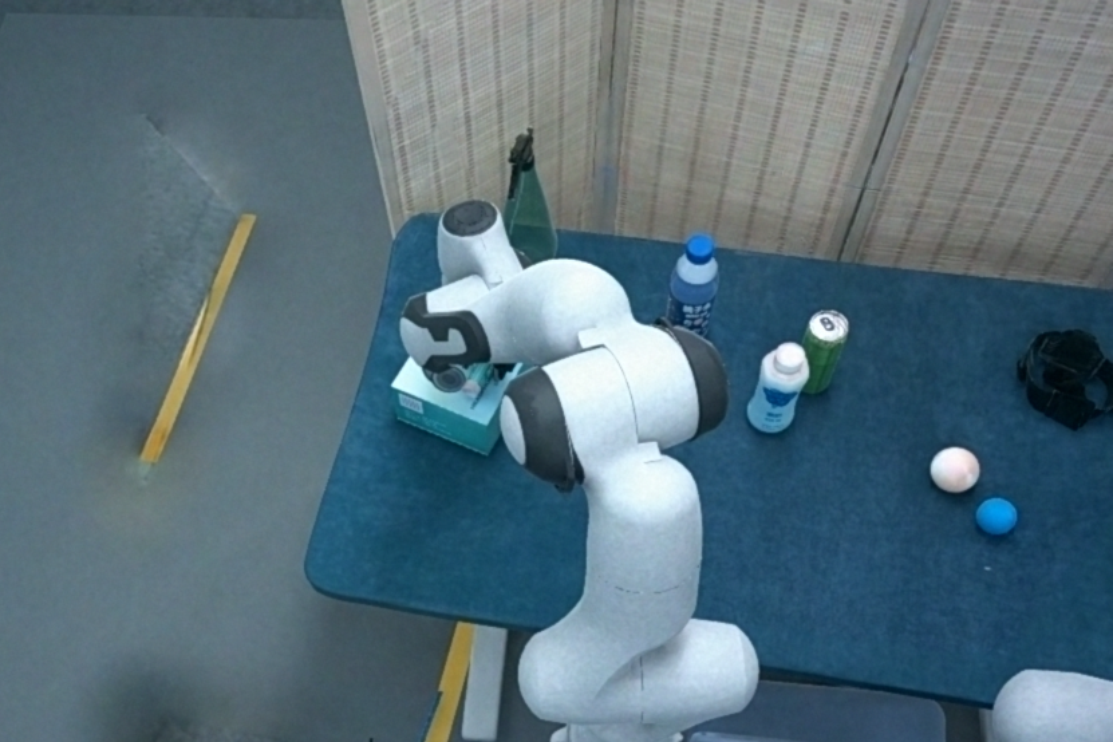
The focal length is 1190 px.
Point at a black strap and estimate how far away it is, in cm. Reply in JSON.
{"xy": [1073, 344], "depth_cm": 175.4}
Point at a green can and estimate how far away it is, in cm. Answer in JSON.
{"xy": [832, 332], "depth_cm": 169.2}
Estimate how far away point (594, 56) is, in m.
2.069
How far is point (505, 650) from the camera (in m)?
2.443
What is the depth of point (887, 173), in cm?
208.3
